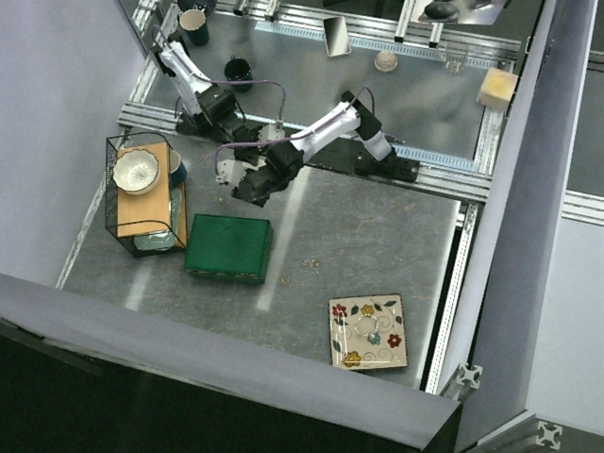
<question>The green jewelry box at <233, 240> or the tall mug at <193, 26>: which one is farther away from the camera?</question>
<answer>the tall mug</answer>
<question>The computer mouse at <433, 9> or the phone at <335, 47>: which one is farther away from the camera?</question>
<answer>the phone</answer>
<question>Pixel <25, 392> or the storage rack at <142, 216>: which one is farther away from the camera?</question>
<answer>pixel <25, 392></answer>
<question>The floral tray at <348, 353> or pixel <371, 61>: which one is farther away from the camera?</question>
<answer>pixel <371, 61></answer>
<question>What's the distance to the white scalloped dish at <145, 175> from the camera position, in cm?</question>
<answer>about 195 centimeters</answer>
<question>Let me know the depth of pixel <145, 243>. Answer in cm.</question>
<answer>about 203 centimeters</answer>
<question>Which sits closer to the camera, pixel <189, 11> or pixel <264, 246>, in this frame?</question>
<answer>pixel <264, 246></answer>
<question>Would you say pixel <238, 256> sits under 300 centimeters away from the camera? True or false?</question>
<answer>true</answer>
